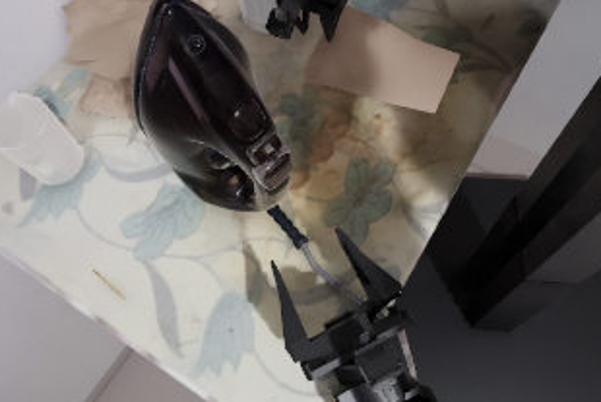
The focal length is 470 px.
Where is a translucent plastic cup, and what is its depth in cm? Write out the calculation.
Location: (28, 125)
Endpoints: (19, 165), (55, 116)
Apparent size = √((55 − 19)² + (165 − 116)²) = 61 px
Physical size ≈ 7.2 cm
Distance from the camera = focal length × physical size / apparent size = 470 × 7.2 / 61 = 55.5 cm
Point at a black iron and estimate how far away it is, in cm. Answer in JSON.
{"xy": [202, 84], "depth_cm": 36.3}
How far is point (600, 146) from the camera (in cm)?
55.2
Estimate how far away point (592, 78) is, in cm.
115.4
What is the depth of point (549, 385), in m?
0.96
